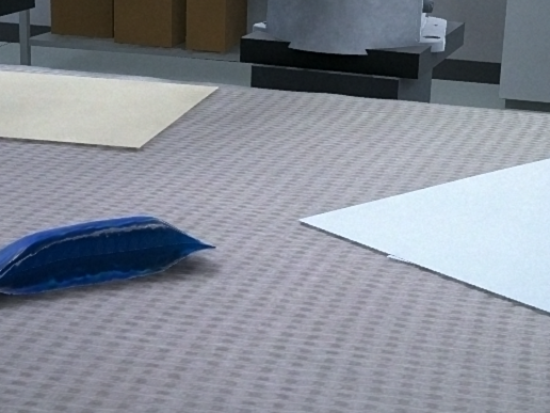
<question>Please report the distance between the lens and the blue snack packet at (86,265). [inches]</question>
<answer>24.5</answer>
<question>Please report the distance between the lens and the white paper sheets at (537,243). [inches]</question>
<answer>27.9</answer>
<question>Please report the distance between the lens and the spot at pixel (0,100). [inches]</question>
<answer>39.5</answer>
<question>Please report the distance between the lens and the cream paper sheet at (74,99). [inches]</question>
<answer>40.0</answer>
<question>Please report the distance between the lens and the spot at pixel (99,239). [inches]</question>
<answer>24.6</answer>
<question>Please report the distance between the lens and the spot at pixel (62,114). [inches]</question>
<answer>38.0</answer>
